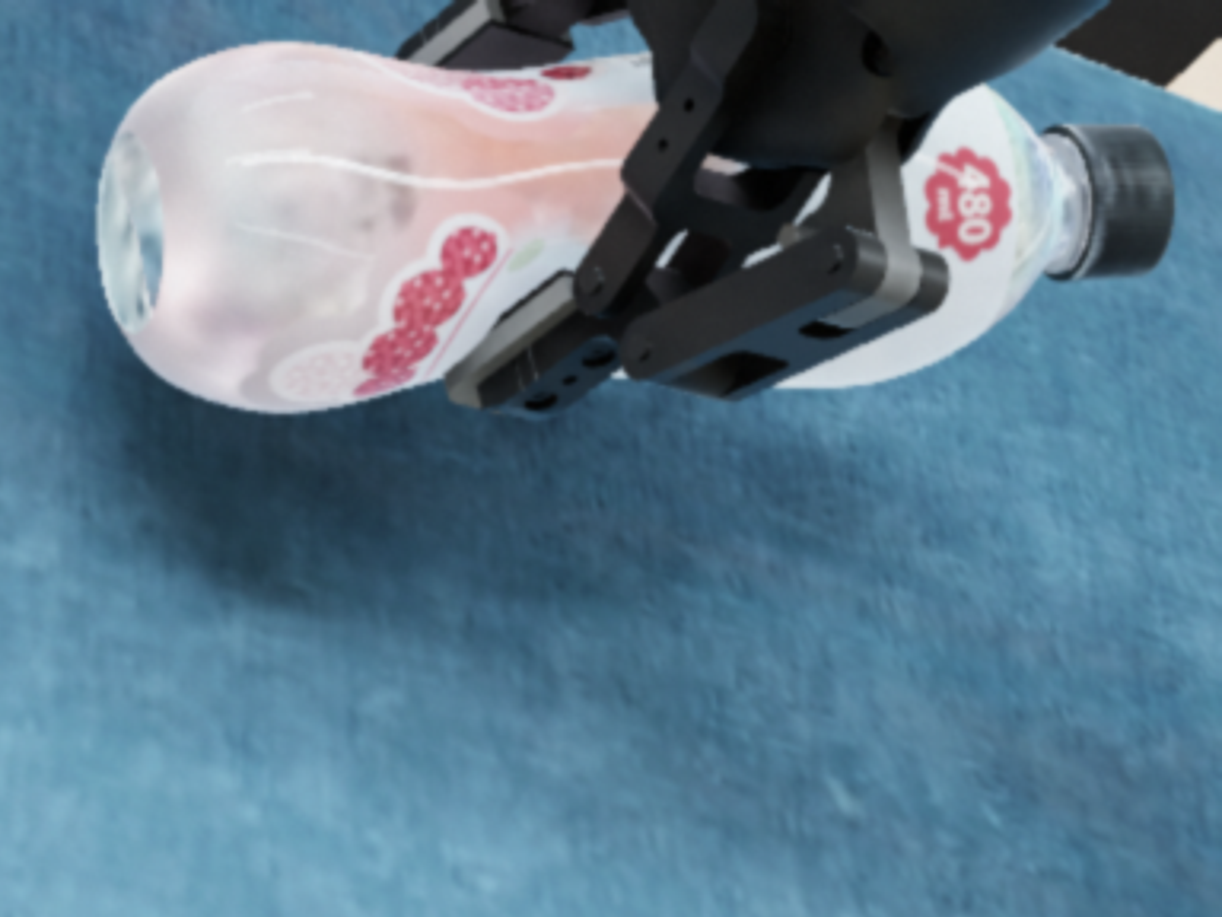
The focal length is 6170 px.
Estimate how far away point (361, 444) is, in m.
1.215
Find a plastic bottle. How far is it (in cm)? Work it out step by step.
Location: (303, 284)
Endpoints: (369, 397), (381, 57)
Size in pixels = √((381 − 369)² + (397 − 57)²) = 340 px
True size ≈ 6.3 cm
Depth = focal length × true size / size in pixels = 6170 × 6.3 / 340 = 114.3 cm
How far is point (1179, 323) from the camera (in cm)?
136.3
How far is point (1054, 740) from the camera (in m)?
1.274
